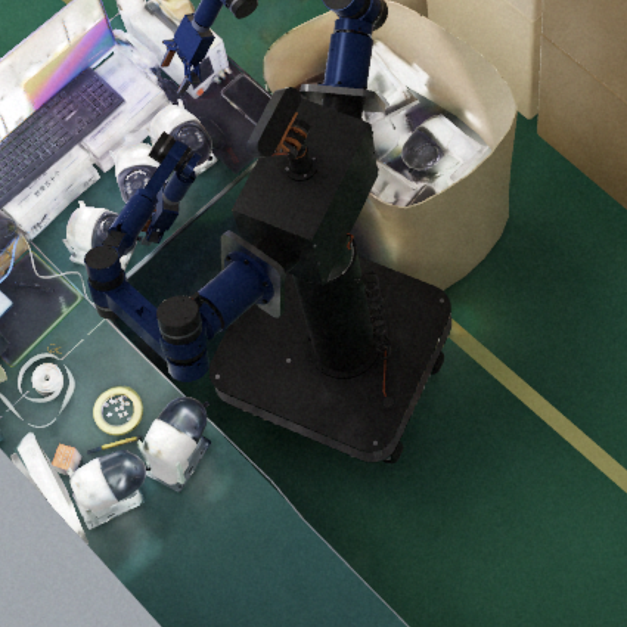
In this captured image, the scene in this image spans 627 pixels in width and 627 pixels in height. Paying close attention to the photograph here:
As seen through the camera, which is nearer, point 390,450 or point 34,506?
point 34,506

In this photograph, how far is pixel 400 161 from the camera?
4.663 metres

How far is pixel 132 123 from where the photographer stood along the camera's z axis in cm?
417.6

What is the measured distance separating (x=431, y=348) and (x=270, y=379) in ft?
1.392

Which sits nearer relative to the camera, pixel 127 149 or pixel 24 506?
pixel 24 506

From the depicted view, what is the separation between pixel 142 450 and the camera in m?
3.813

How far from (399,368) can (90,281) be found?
1.085m

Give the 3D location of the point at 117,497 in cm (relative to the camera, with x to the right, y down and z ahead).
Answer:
(-43.4, 40.8, 374.9)

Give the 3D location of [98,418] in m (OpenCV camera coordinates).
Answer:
(-0.505, 0.245, 3.961)

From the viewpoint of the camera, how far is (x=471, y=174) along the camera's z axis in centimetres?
422.7

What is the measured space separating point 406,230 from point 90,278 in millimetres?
1095

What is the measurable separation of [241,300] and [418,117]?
149.0cm

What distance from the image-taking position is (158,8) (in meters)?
4.203

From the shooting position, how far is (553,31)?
14.305 feet

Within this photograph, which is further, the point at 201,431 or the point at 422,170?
the point at 422,170

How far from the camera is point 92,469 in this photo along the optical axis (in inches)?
147.34

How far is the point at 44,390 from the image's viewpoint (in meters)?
3.988
